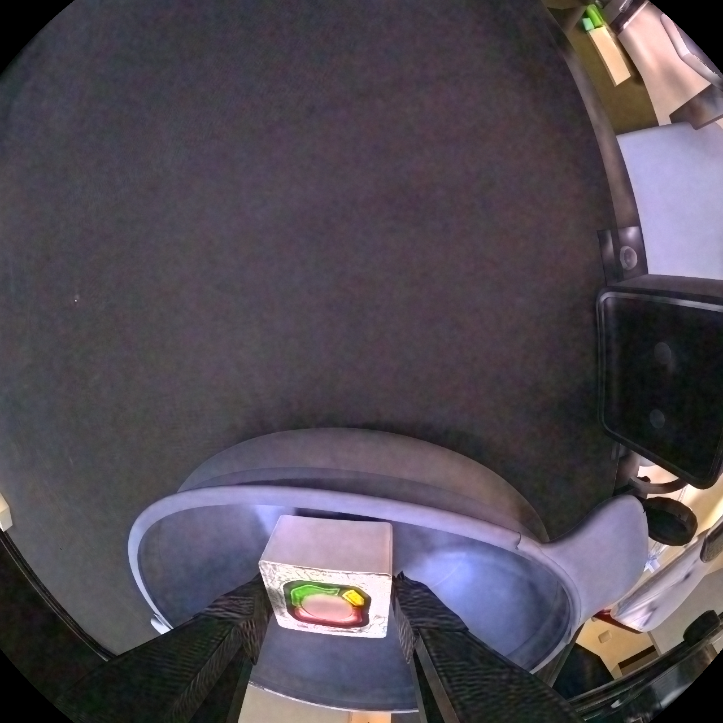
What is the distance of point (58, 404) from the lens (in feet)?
0.370

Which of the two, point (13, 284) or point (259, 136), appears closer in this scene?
point (259, 136)

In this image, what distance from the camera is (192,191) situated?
82 mm

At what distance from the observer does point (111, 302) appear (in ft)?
0.310

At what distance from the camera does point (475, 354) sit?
8.4cm

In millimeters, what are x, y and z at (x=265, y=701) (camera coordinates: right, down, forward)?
(-51, 181, 94)

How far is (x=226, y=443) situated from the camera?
101 mm

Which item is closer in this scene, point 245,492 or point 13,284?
point 245,492

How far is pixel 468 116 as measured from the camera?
68 millimetres

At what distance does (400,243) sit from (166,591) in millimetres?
127

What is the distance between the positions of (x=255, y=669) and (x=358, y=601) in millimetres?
62

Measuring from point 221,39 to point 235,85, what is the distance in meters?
0.031

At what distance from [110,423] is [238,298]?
89 millimetres

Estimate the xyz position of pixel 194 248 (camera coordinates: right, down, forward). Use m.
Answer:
(-0.052, -0.035, 0.086)

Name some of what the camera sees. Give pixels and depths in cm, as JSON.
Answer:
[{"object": "white rectangular block", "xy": [347, 593], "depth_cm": 7.3}]

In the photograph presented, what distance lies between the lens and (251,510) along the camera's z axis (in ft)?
0.335

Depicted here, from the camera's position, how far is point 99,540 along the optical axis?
5.45 inches

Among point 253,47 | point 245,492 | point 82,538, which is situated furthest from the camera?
point 82,538
